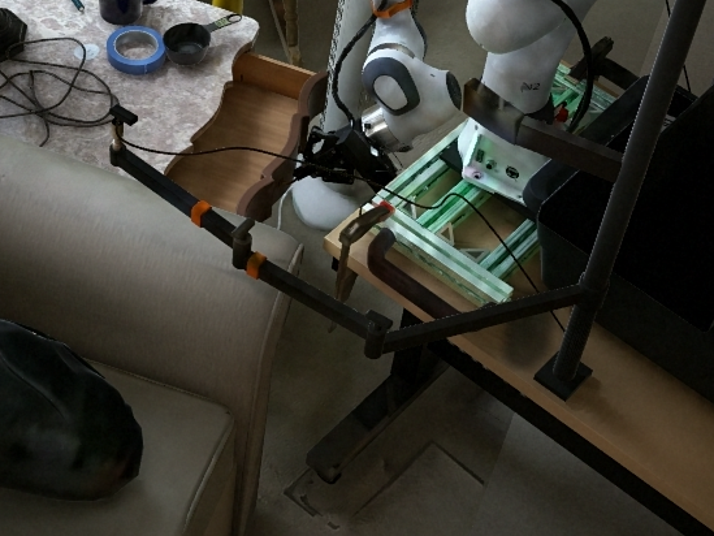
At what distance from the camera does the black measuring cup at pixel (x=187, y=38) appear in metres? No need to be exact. Close to 3.0 meters.
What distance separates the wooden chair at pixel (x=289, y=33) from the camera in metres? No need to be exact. It's 3.7 meters away.
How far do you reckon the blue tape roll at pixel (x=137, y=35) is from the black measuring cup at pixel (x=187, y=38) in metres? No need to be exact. 0.1 meters
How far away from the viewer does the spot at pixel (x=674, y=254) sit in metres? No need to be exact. Looks like 2.2 meters.
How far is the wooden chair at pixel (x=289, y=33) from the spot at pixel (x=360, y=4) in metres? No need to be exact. roughly 0.6 meters
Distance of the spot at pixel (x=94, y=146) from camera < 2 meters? no
